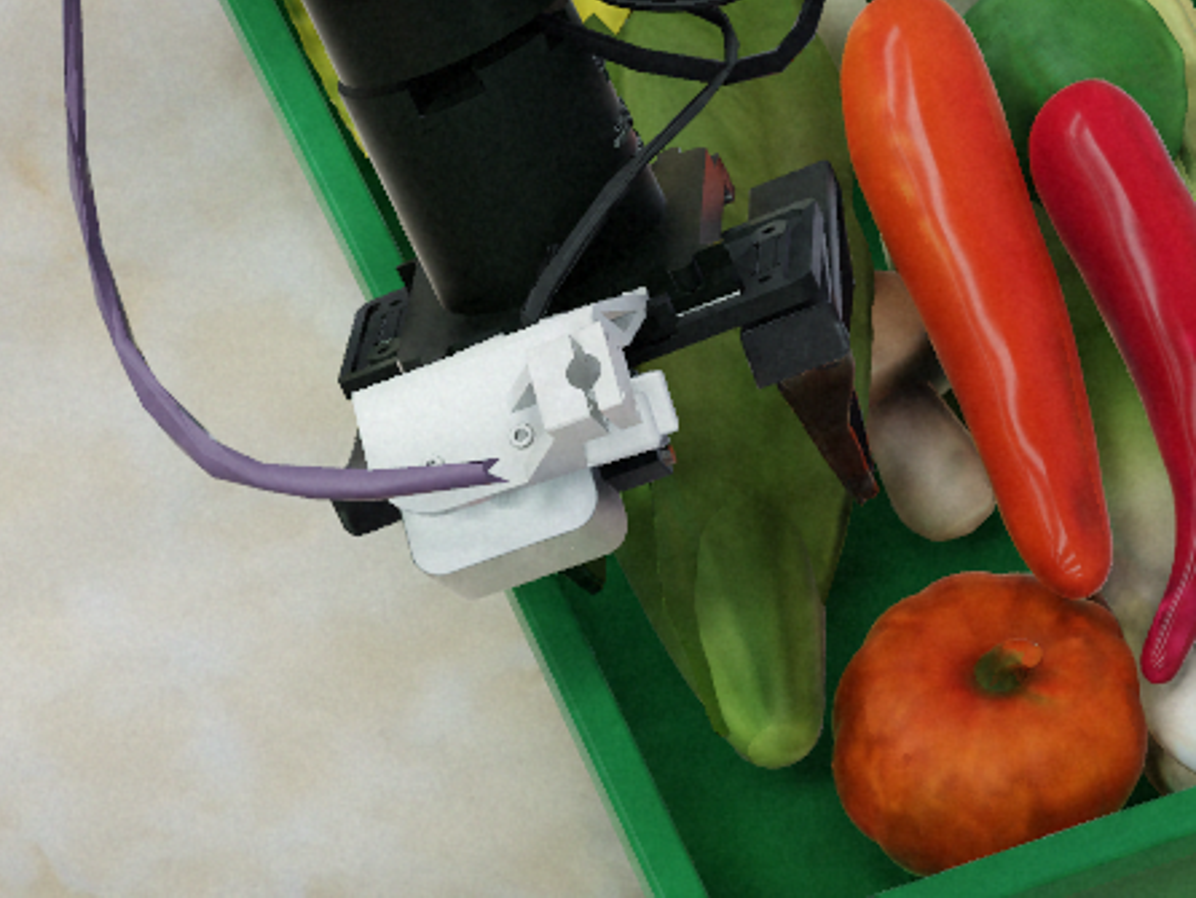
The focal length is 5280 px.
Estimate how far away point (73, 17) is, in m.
1.138
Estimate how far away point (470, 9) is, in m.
1.157
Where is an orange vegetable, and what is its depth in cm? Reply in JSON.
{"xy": [1012, 352], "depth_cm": 127.8}
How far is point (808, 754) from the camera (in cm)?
131.5
